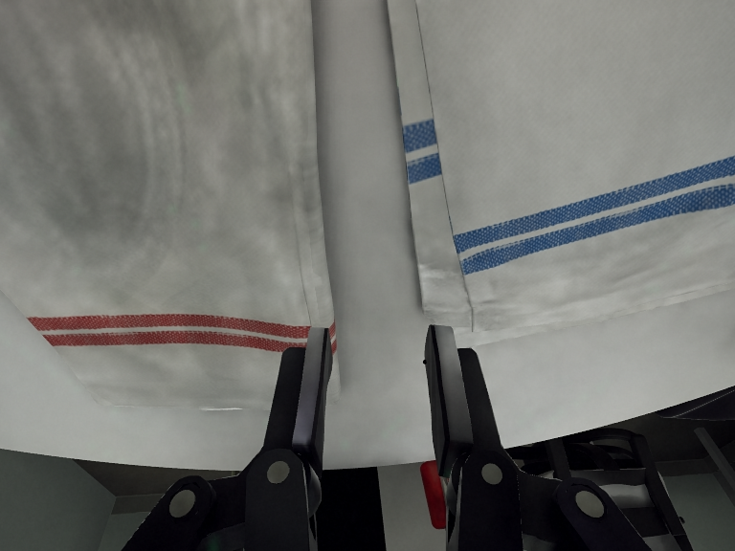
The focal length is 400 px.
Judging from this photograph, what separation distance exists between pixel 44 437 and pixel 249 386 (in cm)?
17.9

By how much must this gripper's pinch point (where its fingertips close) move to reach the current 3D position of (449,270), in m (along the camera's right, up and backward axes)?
(0.037, 0.022, -0.072)

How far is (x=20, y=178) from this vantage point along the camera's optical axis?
13.4cm

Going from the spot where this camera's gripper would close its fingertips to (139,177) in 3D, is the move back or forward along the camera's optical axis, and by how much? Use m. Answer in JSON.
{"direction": "forward", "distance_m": 0.019}

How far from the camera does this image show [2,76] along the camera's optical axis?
0.113 meters

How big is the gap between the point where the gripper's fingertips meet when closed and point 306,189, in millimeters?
63

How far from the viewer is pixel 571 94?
0.142m

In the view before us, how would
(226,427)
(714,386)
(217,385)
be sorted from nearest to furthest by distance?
(217,385)
(226,427)
(714,386)

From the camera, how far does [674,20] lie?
0.420 ft

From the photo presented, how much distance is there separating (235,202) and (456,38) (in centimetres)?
9.5

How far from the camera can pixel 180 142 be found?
0.138m

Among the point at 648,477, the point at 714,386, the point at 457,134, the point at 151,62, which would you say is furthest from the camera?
the point at 648,477

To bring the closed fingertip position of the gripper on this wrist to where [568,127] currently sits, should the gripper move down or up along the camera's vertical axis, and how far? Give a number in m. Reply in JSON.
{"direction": "up", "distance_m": 0.076}

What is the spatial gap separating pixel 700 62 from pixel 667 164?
0.041 m

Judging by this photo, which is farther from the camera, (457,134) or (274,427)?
(457,134)

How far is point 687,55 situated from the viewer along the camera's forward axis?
136mm

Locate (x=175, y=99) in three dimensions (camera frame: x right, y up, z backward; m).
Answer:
(-0.062, 0.057, -0.129)

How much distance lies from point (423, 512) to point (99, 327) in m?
1.863

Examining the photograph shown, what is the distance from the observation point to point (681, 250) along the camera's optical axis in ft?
0.644

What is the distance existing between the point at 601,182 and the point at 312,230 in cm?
12.5

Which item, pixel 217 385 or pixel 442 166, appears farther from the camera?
pixel 217 385

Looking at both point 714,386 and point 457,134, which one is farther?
point 714,386

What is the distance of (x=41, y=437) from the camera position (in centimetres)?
29.4

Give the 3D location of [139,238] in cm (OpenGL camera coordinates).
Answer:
(-9.4, 1.5, -16.4)

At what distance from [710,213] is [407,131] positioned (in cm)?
14.9

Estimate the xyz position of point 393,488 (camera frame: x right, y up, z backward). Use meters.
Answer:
(0.118, -0.960, -1.788)

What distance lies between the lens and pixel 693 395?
338 mm
